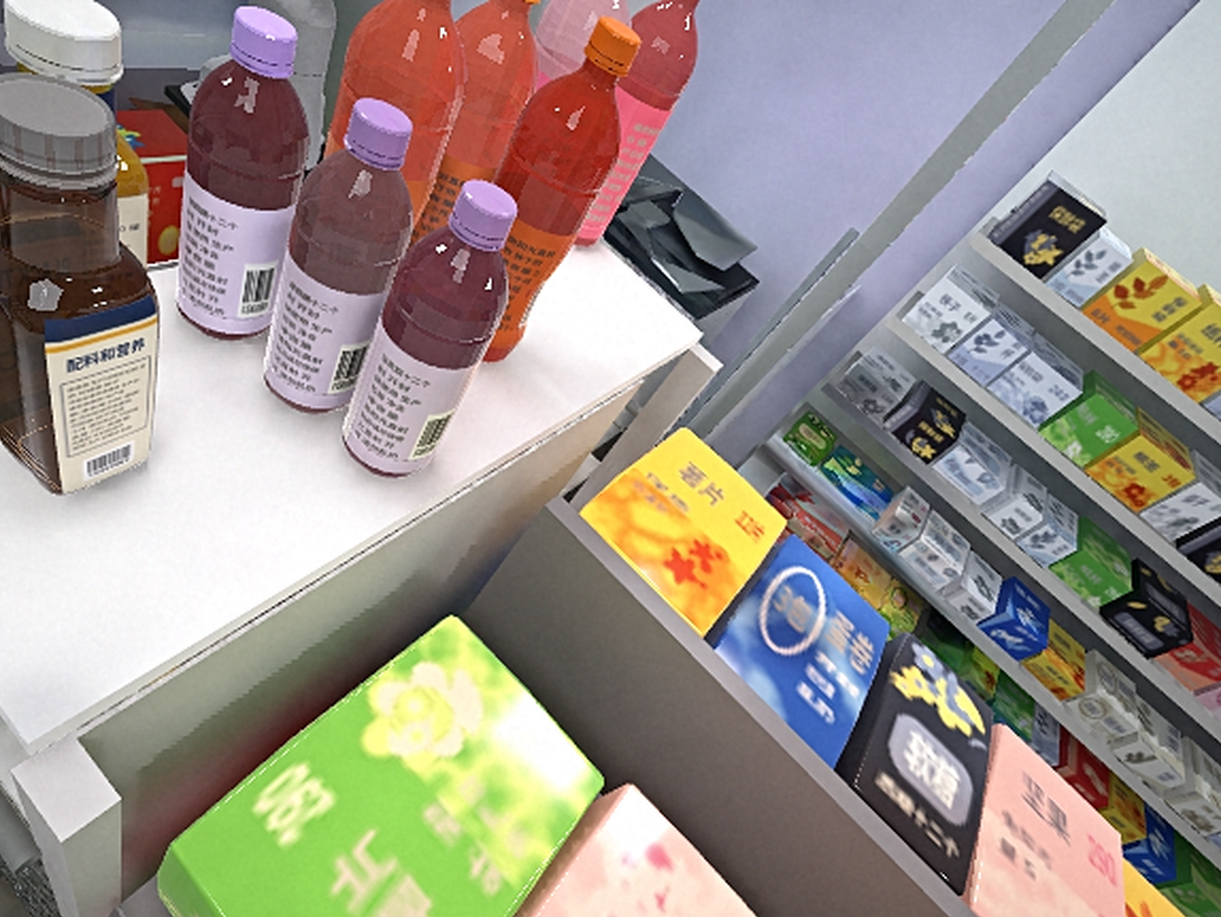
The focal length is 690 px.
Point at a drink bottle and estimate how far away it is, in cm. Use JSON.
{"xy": [435, 318], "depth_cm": 36.5}
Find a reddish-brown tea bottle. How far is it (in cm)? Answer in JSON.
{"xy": [69, 347], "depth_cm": 29.3}
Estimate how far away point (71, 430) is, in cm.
32.9
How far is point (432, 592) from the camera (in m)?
0.71
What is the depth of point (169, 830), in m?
0.61
